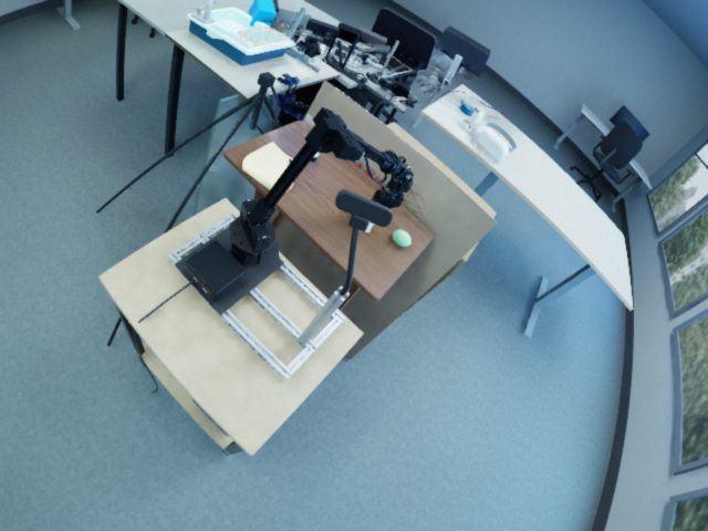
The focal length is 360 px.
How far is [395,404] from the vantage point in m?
1.50

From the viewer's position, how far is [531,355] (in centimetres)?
201.7

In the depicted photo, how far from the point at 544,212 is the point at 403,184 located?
40.52 inches

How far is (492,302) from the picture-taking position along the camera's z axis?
6.923ft

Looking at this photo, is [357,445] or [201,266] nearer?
[201,266]

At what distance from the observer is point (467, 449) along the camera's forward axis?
1511 mm

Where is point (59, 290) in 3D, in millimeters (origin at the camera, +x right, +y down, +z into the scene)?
(-1211, 102, 1125)

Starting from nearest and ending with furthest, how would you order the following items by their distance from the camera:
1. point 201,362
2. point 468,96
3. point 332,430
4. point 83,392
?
point 201,362 → point 83,392 → point 332,430 → point 468,96

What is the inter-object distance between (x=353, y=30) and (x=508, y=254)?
5.978 ft

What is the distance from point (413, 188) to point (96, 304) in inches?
50.51

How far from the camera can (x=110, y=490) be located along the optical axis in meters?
0.87

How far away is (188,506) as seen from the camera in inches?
37.91

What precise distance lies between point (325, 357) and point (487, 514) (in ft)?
4.41

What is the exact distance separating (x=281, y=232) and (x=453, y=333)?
105.3cm

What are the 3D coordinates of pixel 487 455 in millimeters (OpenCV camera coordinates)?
(664, 945, 1533)

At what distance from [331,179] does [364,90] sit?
0.66 meters

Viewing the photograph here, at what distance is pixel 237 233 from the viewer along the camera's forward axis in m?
0.74

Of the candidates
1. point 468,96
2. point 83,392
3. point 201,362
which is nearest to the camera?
point 201,362

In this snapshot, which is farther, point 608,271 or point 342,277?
point 608,271

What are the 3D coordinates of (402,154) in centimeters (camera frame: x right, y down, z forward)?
(14.7, -34.0, 105.8)

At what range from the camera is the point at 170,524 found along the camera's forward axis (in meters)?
0.90

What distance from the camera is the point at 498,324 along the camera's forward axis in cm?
203.0

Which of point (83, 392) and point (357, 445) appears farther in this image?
point (357, 445)
